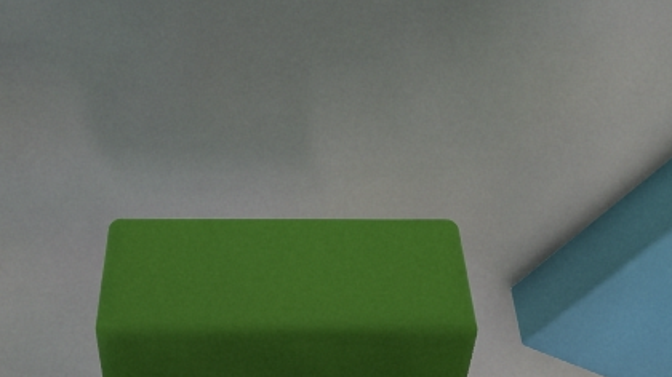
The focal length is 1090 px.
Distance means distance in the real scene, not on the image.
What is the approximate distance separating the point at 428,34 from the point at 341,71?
0.045ft

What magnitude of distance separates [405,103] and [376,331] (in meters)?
0.08

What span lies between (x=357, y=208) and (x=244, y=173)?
20 millimetres

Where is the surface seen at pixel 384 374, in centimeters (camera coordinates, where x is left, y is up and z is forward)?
(-0.4, -1.5, 9.2)

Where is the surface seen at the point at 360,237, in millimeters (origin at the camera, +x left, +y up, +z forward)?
(-2, -4, 94)

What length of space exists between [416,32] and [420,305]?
72mm

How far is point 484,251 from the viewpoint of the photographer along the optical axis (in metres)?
0.19

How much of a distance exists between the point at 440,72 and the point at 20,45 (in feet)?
0.20

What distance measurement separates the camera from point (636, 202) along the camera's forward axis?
0.584 ft

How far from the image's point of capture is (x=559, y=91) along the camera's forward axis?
0.538ft

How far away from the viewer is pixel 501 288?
0.20 m

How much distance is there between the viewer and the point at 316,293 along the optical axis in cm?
9.0

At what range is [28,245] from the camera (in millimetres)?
184

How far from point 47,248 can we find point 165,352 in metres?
0.10

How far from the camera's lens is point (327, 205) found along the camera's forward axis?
0.18m

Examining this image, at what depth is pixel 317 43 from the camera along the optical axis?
0.15 m

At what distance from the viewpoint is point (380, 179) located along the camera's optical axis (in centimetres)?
17.6

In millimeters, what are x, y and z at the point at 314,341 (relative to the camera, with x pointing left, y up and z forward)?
(2, -12, 88)
